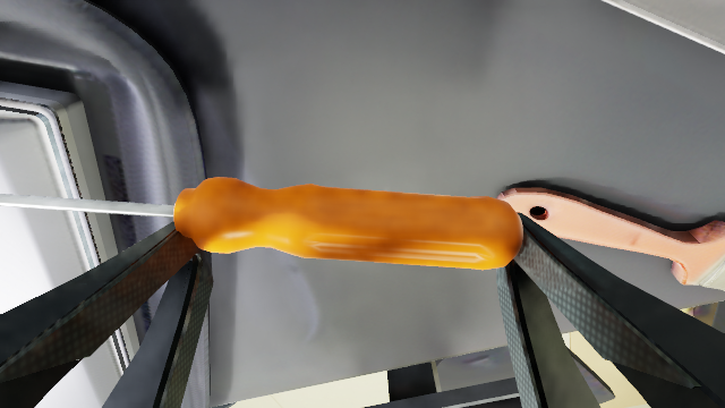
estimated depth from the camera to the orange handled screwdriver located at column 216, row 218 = 0.085m
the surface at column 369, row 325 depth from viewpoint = 0.231m
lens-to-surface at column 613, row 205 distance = 0.182m
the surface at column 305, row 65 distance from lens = 0.141m
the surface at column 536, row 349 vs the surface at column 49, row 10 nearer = The surface at column 536, row 349
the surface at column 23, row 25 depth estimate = 0.123m
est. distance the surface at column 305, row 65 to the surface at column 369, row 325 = 0.161m
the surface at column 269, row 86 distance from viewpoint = 0.146m
